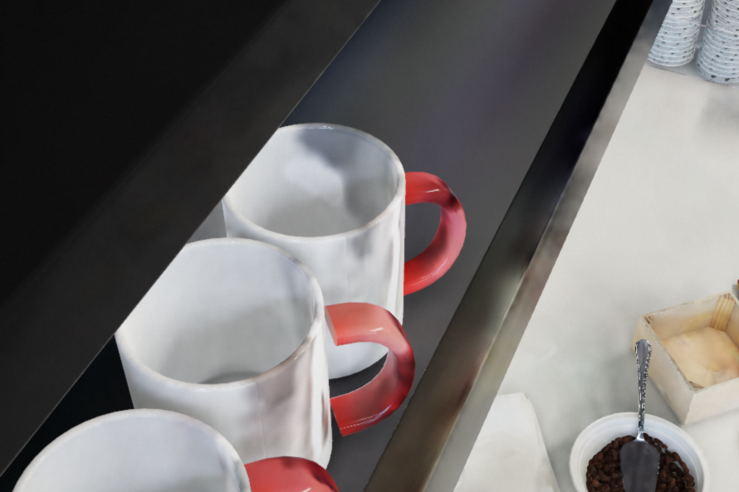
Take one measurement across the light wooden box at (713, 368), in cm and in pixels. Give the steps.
True span ~ 14.6 cm
Edges: (692, 300), (727, 412)
Span in pixels = sqrt((727 - 692)**2 + (412 - 300)**2) = 117 px
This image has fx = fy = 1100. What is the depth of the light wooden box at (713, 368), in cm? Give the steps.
Distance from the camera = focal length * true span / span in pixels = 1100 * 14.6 / 117 = 137.3 cm
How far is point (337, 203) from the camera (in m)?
0.55
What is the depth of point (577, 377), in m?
1.38
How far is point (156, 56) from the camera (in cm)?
19.7
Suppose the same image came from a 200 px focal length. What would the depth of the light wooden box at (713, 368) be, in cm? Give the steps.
Distance from the camera = focal length * true span / span in pixels = 200 * 14.6 / 117 = 25.0 cm
